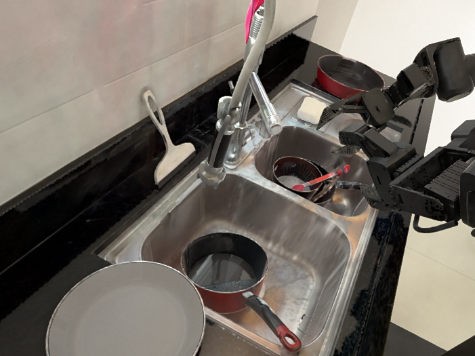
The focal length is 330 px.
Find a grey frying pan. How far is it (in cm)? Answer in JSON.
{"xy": [141, 348], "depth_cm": 47.5}
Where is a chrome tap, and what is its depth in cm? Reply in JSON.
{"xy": [255, 43], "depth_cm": 40.5}
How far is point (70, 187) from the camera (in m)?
0.545
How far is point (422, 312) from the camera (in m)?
1.767
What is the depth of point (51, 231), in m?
0.554
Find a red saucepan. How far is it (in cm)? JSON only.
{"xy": [221, 255], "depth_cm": 83.5}
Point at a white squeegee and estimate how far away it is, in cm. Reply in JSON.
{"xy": [172, 154], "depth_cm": 70.3}
